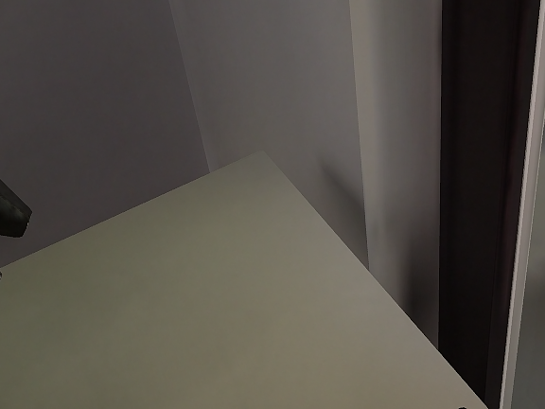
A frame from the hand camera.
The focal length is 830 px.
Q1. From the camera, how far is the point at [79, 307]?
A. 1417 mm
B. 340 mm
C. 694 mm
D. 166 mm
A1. C

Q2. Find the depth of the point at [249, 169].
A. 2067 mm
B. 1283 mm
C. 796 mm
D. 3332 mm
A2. C

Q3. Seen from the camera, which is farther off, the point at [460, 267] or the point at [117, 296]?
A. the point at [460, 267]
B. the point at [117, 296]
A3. A

